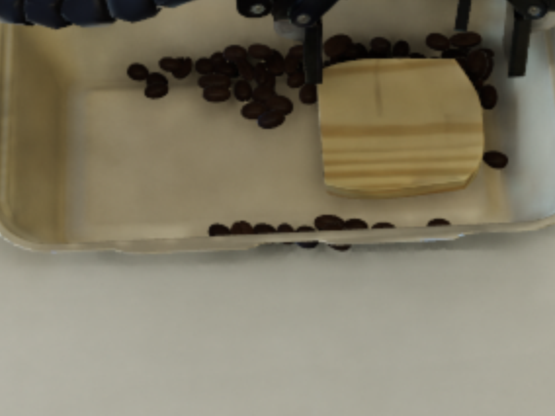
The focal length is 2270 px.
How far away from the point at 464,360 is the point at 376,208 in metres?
0.081

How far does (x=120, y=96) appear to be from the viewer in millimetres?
969

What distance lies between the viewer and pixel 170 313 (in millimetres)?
901

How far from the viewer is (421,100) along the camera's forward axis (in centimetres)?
94.4

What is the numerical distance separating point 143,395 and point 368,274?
0.344 ft

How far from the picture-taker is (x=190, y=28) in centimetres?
97.0

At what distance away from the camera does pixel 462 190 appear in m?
0.933

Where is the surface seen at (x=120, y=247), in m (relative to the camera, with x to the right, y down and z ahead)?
(-0.060, 0.015, 0.868)

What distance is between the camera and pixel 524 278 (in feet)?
2.978

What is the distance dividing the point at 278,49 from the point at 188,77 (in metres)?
0.040

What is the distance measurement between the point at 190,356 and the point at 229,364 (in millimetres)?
16

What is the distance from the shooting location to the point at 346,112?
94.2cm

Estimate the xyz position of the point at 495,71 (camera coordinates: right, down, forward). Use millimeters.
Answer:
(94, -59, 974)

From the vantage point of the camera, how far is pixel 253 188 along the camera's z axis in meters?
0.936

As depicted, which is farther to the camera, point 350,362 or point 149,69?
point 149,69
